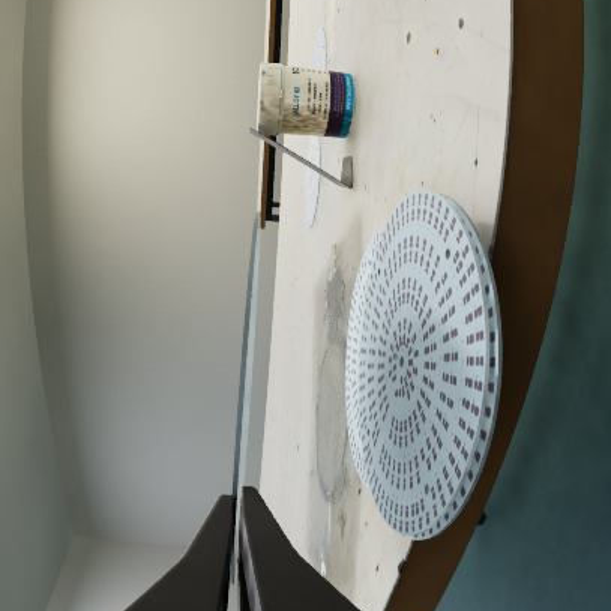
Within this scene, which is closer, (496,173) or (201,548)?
(201,548)

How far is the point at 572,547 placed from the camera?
0.989 metres

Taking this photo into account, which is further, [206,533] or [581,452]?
[581,452]

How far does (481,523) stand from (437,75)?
5.345 feet

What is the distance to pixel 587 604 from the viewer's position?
86.3 centimetres

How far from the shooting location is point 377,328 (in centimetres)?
21.2

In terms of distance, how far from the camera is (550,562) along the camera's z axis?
1.061 m

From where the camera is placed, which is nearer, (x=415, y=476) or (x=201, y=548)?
(x=201, y=548)

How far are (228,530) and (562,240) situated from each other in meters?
0.148

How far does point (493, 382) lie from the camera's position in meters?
0.113

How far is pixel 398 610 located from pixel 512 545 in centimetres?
134.9

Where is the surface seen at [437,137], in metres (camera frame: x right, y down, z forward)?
(0.060, -0.075, 0.197)

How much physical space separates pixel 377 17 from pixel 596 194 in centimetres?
105.8

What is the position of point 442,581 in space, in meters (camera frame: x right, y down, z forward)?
(0.075, 0.138, 0.207)

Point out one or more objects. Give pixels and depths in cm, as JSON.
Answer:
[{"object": "solder paste jar", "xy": [305, 110], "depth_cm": 34.8}]

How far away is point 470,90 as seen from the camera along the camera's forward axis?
0.163m

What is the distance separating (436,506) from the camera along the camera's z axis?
0.428ft

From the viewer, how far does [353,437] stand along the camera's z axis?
25.8 centimetres
